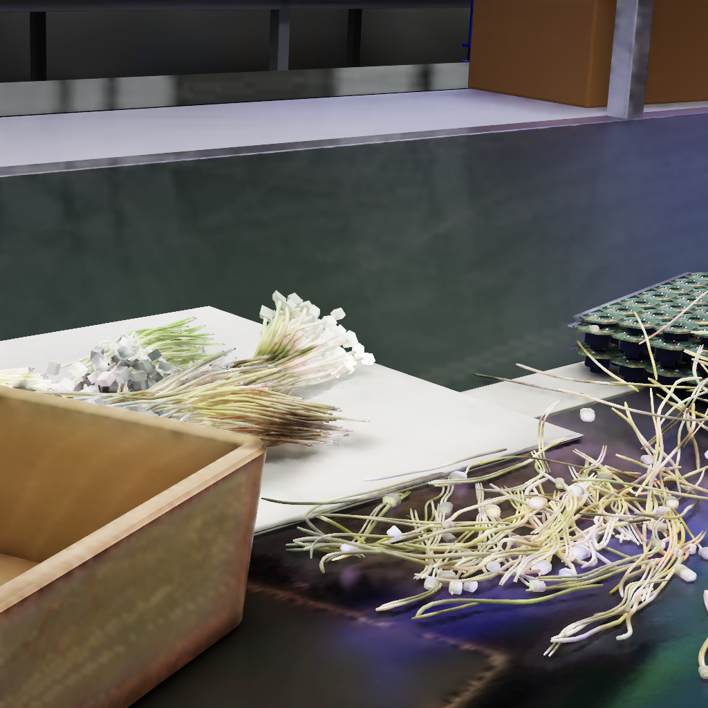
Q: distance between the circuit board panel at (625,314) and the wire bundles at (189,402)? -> 0.249 m
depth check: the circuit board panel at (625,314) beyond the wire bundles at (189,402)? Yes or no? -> Yes
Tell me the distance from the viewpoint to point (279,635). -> 0.452 m
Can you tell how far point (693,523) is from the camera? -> 0.551 m
